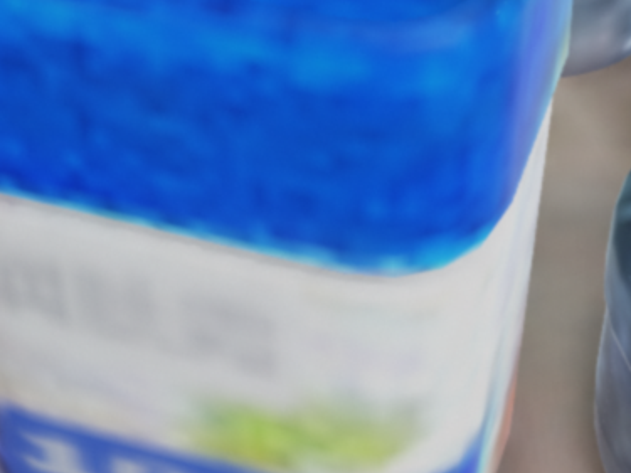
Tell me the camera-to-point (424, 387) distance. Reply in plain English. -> Estimated at 166 mm.
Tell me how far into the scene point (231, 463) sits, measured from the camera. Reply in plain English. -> The camera is 179 mm from point (231, 463).
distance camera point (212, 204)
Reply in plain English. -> The depth is 152 mm.
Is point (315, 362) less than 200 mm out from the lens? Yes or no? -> yes
